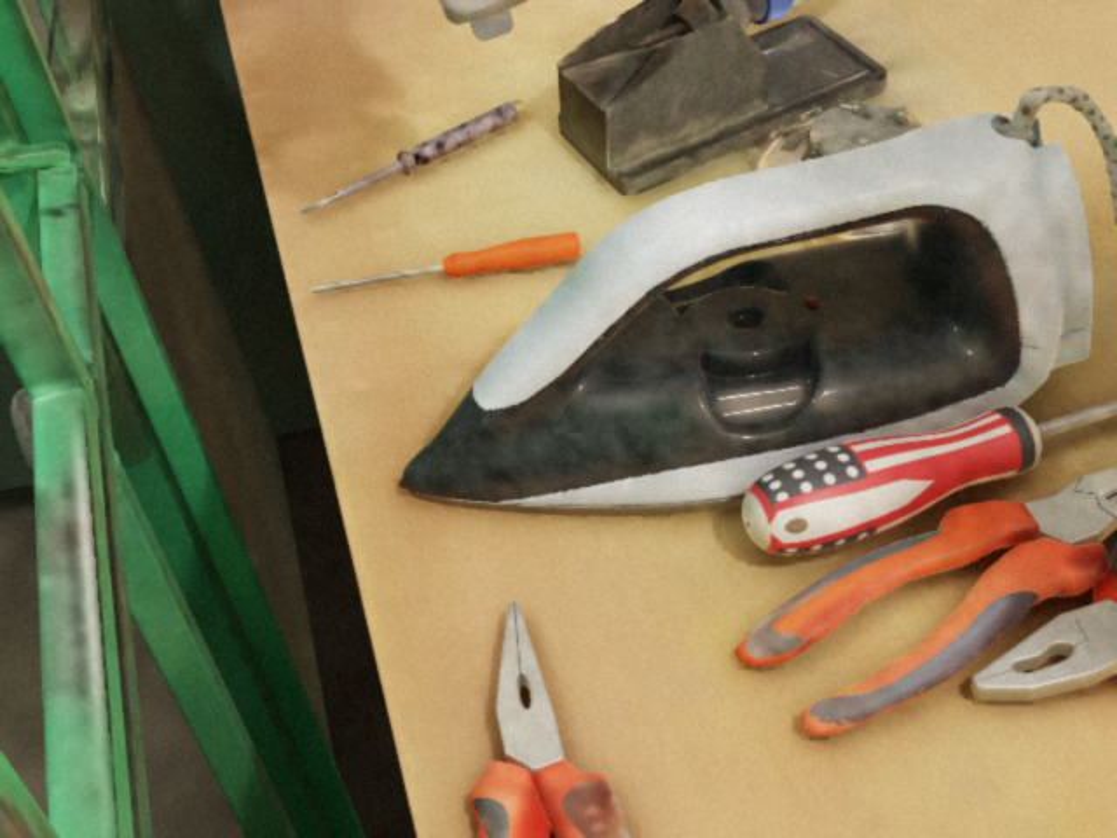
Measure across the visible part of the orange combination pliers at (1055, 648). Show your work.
Actual size ≈ 2.4 cm
Opposite edges: (1039, 628), (1085, 687)
Size in pixels = √((1085 - 1039)² + (687 - 628)²) = 75 px
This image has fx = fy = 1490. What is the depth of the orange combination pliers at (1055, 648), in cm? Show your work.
Depth = focal length · actual size / size in pixels = 1490 · 2.4 / 75 = 47.7 cm
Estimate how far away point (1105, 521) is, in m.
0.539
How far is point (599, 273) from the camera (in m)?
0.541
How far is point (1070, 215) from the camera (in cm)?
54.5
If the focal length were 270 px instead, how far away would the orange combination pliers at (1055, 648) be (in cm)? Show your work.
Depth = focal length · actual size / size in pixels = 270 · 2.4 / 75 = 8.6 cm
